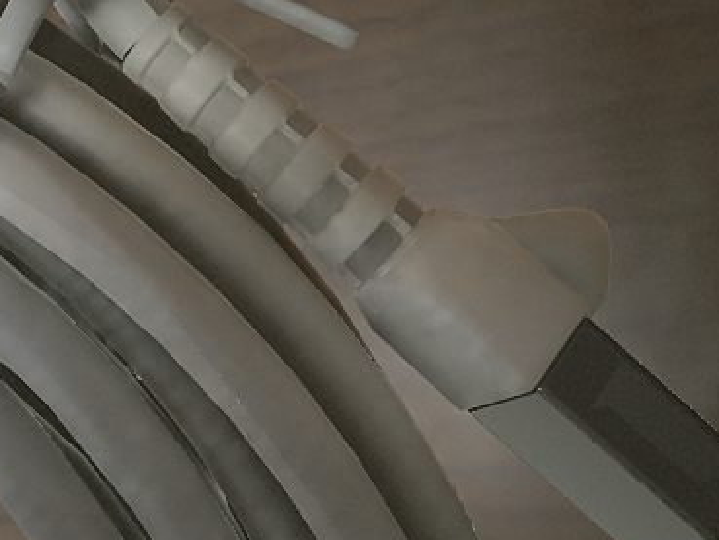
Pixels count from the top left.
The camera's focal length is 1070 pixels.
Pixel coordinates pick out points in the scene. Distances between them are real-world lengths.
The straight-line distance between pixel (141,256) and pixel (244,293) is 7 mm.
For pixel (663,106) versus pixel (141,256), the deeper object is pixel (663,106).
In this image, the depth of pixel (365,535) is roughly 66 mm.
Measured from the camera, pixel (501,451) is 160 mm away.
